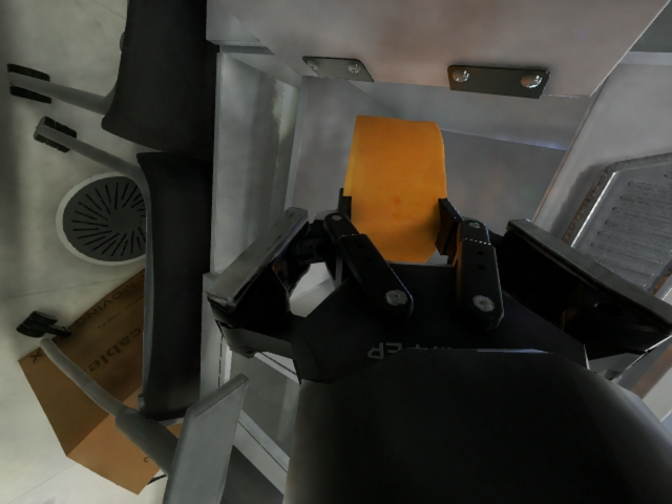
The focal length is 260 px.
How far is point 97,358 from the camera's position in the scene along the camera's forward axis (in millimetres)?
583

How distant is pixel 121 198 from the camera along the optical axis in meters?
0.643

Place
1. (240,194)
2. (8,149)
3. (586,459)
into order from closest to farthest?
(586,459) → (240,194) → (8,149)

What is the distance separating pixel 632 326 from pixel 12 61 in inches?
32.04

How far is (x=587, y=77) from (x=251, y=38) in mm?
227

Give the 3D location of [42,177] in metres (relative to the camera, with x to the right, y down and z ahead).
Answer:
(-0.590, -0.149, 0.521)

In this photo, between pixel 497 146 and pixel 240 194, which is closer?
pixel 240 194

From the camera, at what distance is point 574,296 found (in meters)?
0.088

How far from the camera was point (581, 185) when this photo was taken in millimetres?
133

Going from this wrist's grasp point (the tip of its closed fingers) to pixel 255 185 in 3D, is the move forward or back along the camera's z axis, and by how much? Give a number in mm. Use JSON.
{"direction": "forward", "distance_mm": 169}

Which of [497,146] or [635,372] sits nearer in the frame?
[635,372]

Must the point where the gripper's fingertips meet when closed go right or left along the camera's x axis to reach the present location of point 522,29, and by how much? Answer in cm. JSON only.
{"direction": "right", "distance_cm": 3.6}

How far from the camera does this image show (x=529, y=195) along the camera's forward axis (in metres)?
0.373

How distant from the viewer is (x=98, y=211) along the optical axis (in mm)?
612

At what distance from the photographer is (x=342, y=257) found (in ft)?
0.325

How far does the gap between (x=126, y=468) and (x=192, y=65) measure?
0.712 m

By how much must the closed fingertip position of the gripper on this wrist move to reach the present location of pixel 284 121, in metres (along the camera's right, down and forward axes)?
(-0.101, -0.137, 0.170)

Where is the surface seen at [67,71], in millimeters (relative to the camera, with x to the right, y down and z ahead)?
(-516, -346, 498)

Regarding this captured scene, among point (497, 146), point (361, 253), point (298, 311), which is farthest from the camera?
point (497, 146)

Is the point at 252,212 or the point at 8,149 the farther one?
the point at 8,149

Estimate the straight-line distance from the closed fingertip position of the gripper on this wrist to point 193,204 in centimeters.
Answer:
28.1

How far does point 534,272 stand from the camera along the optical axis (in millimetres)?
107

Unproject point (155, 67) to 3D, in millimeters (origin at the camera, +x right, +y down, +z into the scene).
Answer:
(-173, -177, 249)

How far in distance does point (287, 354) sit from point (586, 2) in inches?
5.66

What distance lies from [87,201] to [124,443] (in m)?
0.520

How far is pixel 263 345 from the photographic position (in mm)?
82

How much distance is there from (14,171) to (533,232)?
799 mm
